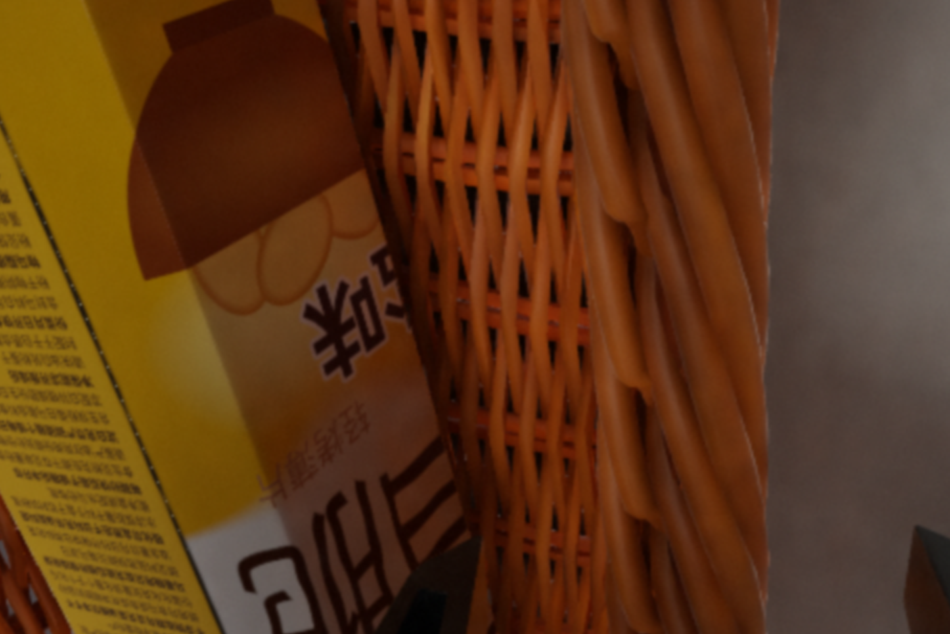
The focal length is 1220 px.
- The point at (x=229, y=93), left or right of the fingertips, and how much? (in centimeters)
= 6.0 left
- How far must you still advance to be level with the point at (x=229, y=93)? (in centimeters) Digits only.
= 6.3
